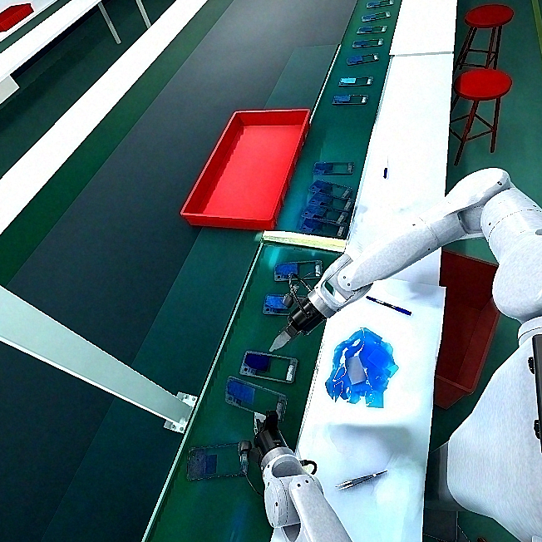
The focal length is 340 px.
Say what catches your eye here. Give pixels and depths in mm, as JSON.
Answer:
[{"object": "red tray", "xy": [244, 199], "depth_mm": 1420}]

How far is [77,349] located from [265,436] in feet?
1.385

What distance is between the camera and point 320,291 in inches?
30.05

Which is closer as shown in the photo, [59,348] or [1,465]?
[59,348]

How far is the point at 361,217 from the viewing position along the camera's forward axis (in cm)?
123.7

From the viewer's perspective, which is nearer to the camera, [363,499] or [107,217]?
[363,499]

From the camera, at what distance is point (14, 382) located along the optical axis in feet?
3.671

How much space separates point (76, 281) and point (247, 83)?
143.4cm

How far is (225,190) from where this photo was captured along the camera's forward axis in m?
1.475

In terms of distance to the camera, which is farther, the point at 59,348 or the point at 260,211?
the point at 260,211

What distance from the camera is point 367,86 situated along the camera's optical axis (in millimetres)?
1761

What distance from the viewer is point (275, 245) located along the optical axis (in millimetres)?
1258

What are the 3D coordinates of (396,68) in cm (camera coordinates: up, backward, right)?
(102.5, -176.8, 63.7)

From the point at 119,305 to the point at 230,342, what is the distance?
1.509 feet

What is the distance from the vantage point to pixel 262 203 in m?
1.385

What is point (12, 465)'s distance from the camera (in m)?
0.955

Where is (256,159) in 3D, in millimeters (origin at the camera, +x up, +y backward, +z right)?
(503, -1561, -65)

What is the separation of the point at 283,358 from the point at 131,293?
0.626m
